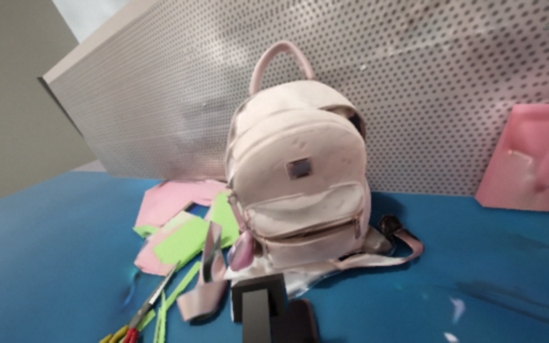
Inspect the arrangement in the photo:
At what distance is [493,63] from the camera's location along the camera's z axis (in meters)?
0.25

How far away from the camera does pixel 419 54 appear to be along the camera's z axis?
27.7cm

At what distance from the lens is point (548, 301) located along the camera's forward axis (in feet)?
0.65

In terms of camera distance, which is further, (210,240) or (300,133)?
(210,240)

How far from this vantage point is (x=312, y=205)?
0.790 ft

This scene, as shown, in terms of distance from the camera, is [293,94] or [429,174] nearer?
[293,94]

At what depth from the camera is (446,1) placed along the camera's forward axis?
0.24 metres

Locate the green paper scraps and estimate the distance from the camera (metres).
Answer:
(171, 301), 0.299 metres

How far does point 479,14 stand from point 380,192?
30.6 cm

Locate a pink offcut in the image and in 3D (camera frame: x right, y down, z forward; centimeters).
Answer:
(149, 261), at (-27.1, 19.4, 38.8)

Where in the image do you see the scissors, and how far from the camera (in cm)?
(145, 307), 29.4 cm

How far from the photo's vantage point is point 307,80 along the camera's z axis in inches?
10.36

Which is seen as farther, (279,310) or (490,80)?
(490,80)

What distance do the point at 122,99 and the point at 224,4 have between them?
1.717 feet

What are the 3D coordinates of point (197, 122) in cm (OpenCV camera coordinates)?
(-23.0, -14.7, 53.8)

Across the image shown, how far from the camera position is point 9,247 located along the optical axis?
60.6cm

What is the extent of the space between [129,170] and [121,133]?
9.00 inches

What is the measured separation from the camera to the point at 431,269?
0.819ft

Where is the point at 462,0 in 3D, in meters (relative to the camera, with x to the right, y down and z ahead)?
(0.249, -0.226, 0.237)

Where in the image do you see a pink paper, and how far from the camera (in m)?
(162, 197), 0.637 m

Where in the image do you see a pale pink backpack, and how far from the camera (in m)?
[280,133], 0.191 m

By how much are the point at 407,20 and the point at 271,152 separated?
294 mm

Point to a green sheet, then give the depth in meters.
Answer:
(195, 233), 0.426 meters
